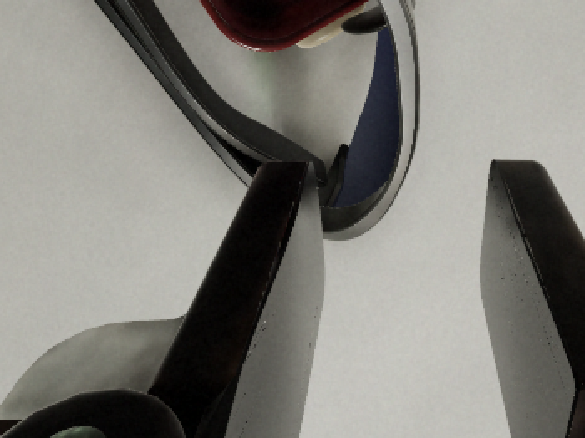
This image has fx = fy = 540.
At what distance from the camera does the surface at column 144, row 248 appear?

16.5 cm

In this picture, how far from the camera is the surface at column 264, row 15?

11.6 cm

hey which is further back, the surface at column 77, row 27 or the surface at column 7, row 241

The surface at column 7, row 241

